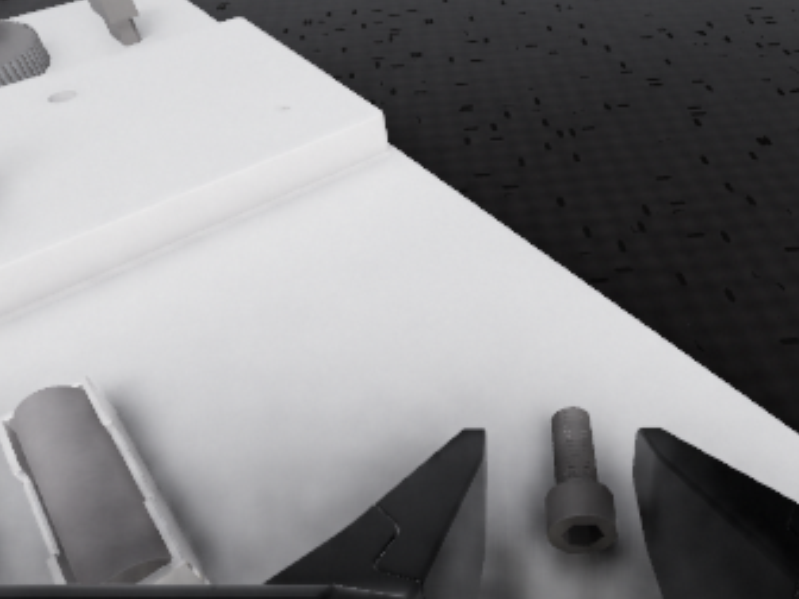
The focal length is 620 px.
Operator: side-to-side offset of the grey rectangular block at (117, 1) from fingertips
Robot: left: 6.6 inches
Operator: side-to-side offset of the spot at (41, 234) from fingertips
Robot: left: 5.1 inches
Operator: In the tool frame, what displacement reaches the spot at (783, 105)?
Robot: right: 3.8 inches; up: 2.3 inches; forward: 6.4 inches
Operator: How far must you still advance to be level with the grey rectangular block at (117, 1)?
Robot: approximately 7.7 inches
